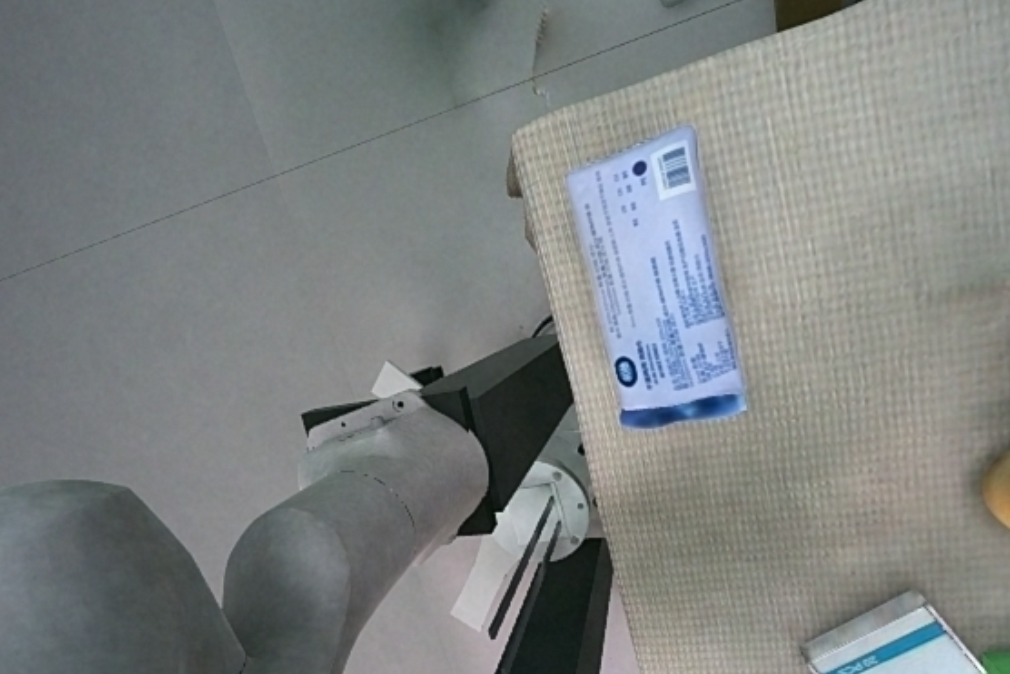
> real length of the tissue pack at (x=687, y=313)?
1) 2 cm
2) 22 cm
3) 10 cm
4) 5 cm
2
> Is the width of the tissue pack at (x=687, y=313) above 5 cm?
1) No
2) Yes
2
